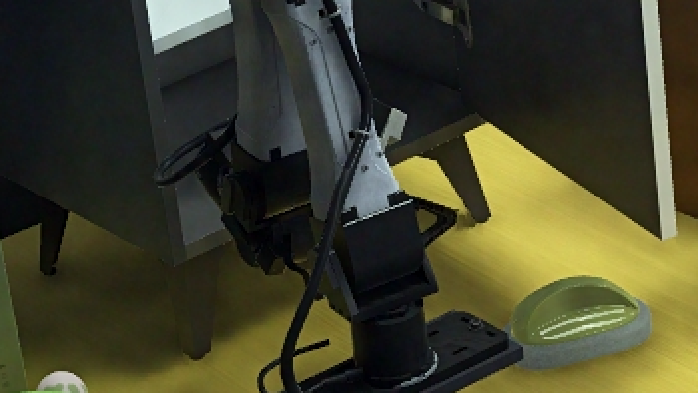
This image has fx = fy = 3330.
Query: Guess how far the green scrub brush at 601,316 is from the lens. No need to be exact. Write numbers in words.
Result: Three hundred five centimetres.
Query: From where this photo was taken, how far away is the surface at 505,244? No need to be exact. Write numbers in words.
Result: Three hundred twenty-seven centimetres.
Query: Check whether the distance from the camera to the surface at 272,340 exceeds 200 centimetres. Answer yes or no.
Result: Yes.
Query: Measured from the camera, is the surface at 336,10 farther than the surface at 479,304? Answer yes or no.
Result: No.
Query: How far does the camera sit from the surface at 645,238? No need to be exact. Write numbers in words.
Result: Three hundred twenty-four centimetres.
